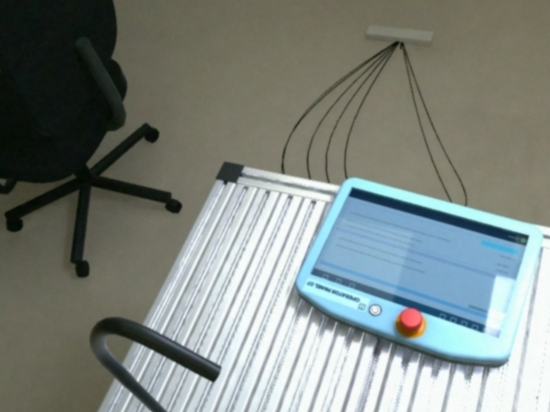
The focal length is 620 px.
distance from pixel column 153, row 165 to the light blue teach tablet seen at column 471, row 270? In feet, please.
5.3 feet.
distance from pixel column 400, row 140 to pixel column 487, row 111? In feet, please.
1.1 feet.
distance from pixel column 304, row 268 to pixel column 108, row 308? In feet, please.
4.0 feet.
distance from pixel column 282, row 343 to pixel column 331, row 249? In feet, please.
0.5 feet.
